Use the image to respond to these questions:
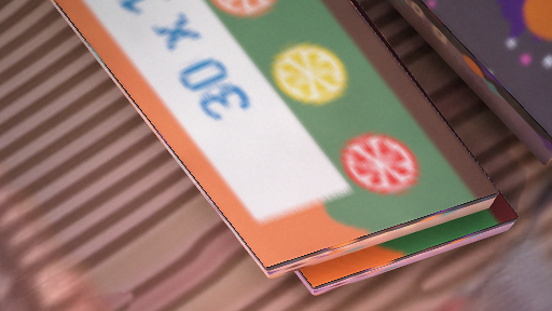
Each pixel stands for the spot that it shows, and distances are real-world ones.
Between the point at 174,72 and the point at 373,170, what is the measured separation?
3.17 inches

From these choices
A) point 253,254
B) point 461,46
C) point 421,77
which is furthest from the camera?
point 421,77

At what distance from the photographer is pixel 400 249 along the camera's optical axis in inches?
18.44

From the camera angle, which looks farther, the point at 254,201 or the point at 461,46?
the point at 461,46

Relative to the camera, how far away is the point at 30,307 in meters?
0.50

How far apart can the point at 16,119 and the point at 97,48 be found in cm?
8.0

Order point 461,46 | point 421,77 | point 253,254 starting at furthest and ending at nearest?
point 421,77 → point 461,46 → point 253,254

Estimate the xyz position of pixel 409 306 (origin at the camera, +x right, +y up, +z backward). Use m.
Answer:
(0.052, -0.059, -0.493)

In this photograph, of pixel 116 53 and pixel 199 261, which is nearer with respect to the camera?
pixel 116 53

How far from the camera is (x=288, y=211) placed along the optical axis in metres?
0.44

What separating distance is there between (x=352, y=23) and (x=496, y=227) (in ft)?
0.31

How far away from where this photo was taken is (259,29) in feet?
1.50

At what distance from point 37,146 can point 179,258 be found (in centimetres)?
7.7

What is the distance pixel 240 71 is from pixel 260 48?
1.1 cm

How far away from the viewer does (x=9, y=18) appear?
1.747 ft

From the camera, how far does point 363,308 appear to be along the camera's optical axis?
494 millimetres

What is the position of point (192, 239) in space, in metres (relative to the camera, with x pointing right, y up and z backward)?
(-0.034, -0.034, -0.504)

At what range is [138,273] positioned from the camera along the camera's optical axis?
0.50m

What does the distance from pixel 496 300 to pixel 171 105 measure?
0.15 meters

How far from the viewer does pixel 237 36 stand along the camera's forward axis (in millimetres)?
458

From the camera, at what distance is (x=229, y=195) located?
44.5 cm

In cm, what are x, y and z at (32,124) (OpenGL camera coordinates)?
(-10.1, 1.3, -52.1)

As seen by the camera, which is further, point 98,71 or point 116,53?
point 98,71
